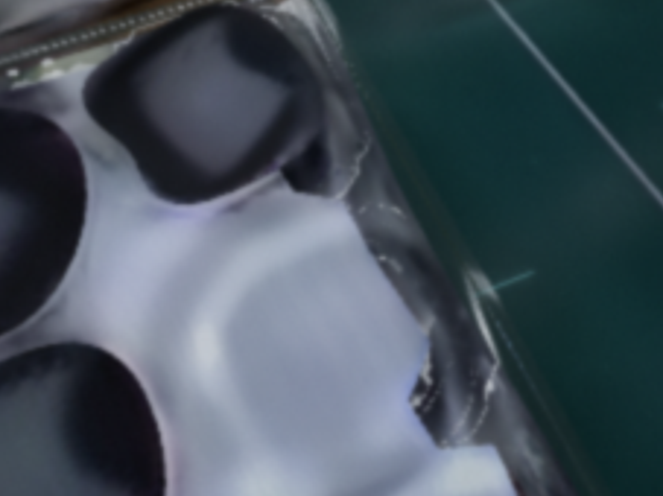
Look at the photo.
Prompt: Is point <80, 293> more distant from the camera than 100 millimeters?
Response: yep

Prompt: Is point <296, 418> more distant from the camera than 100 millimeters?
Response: yep

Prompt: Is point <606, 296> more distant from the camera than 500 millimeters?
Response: nope

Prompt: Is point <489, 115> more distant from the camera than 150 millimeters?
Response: yep

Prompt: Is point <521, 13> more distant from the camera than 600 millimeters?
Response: nope

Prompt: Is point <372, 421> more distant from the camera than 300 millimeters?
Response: nope

